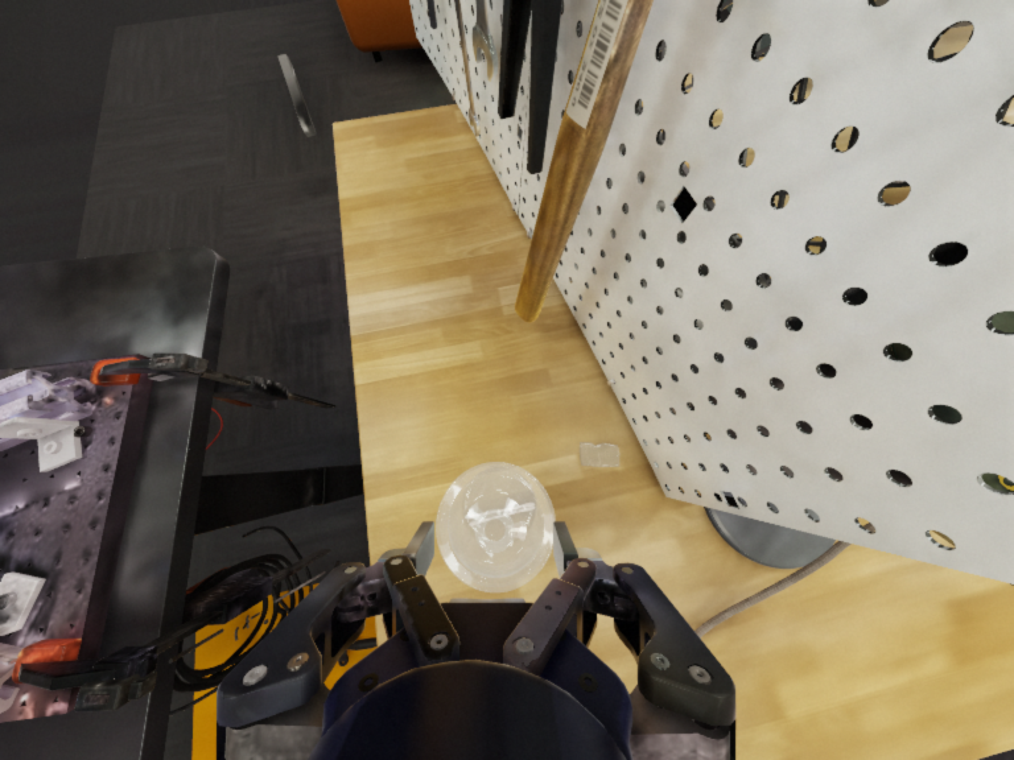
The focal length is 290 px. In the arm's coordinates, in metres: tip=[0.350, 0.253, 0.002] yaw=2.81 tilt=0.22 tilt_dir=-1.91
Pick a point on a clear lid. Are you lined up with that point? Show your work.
Clear lid: at (477, 538)
Going straight down, the gripper lands at: (495, 526)
Gap right in the image ≈ -0.013 m
Gap up in the image ≈ -0.008 m
Image right, in the arm's axes = (cos(yaw), sin(yaw)) = (cos(2.81), sin(2.81)) = (-0.946, 0.326)
Image up, in the arm's axes = (-sin(yaw), cos(yaw)) = (-0.326, -0.946)
Move = gap right × image right + gap up × image up = -0.013 × (-0.946, 0.326) + (-0.008) × (-0.326, -0.946) = (0.015, 0.003) m
New position = tip + move = (0.350, 0.253) + (0.015, 0.003) = (0.365, 0.256) m
Length of the move = √(0.015² + 0.003²) = 0.015 m
Lined up (within 0.02 m)? 0.015 < 0.02, so yes
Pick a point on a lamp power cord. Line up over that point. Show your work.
Lamp power cord: at (788, 582)
Going straight down, the gripper lands at: (495, 526)
Gap right in the image ≈ 0.257 m
Gap up in the image ≈ -0.061 m
Image right, in the arm's axes = (cos(yaw), sin(yaw)) = (cos(2.81), sin(2.81)) = (-0.946, 0.326)
Image up, in the arm's axes = (-sin(yaw), cos(yaw)) = (-0.326, -0.946)
Move = gap right × image right + gap up × image up = 0.257 × (-0.946, 0.326) + (-0.061) × (-0.326, -0.946) = (-0.223, 0.141) m
New position = tip + move = (0.350, 0.253) + (-0.223, 0.141) = (0.127, 0.394) m
Length of the move = √((-0.223)² + 0.141²) = 0.264 m
Lined up already (within 0.02 m)? 0.264 ≥ 0.02, so no
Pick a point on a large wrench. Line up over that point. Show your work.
Large wrench: at (482, 21)
Going straight down, the gripper lands at: (495, 526)
Gap right in the image ≈ -0.013 m
Gap up in the image ≈ 0.428 m
Image right, in the arm's axes = (cos(yaw), sin(yaw)) = (cos(2.81), sin(2.81)) = (-0.946, 0.326)
Image up, in the arm's axes = (-sin(yaw), cos(yaw)) = (-0.326, -0.946)
Move = gap right × image right + gap up × image up = -0.013 × (-0.946, 0.326) + 0.428 × (-0.326, -0.946) = (-0.127, -0.409) m
New position = tip + move = (0.350, 0.253) + (-0.127, -0.409) = (0.223, -0.156) m
Length of the move = √((-0.127)² + (-0.409)²) = 0.428 m
Lined up already (within 0.02 m)? 0.428 ≥ 0.02, so no
